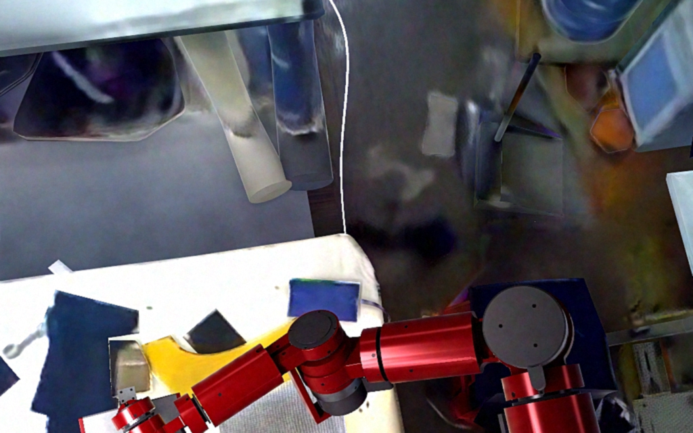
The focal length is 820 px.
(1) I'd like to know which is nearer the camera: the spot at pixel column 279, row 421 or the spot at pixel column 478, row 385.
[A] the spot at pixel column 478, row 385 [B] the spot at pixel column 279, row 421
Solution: B
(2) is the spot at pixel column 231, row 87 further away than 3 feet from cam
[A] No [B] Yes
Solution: B
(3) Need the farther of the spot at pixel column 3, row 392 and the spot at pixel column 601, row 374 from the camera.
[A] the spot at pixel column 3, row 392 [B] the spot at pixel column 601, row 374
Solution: B
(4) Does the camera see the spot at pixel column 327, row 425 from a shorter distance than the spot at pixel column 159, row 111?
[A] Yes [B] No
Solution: A
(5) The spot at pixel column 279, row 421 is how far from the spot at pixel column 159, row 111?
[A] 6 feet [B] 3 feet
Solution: B
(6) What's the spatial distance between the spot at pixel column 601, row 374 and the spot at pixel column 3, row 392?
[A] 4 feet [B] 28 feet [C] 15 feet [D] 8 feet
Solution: A
